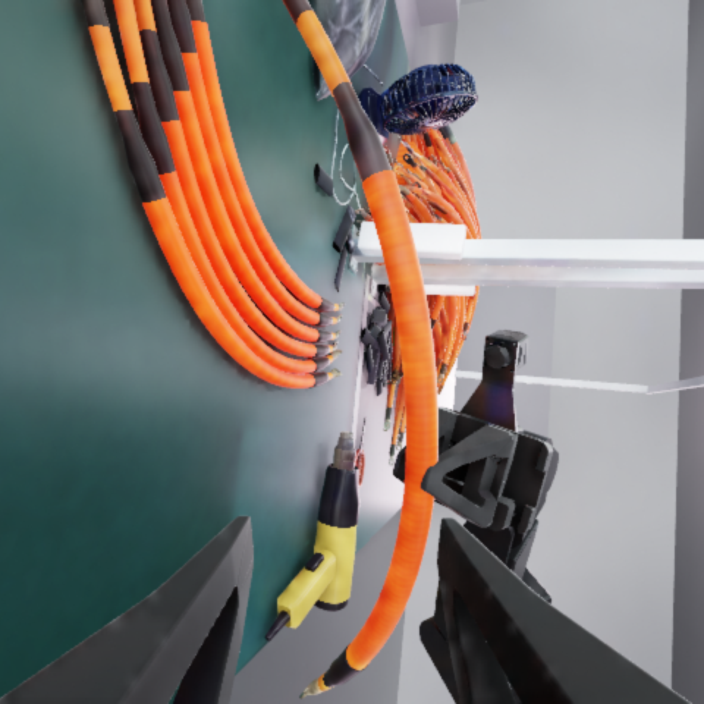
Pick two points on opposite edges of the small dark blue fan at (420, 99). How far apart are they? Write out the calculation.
True size ~ 10.3 cm
Opposite edges: (410, 72), (431, 128)
Size in the image = sqrt((431 - 410)**2 + (128 - 72)**2) = 60 px
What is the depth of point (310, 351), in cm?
59.8
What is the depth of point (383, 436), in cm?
112.7
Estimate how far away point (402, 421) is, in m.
1.222
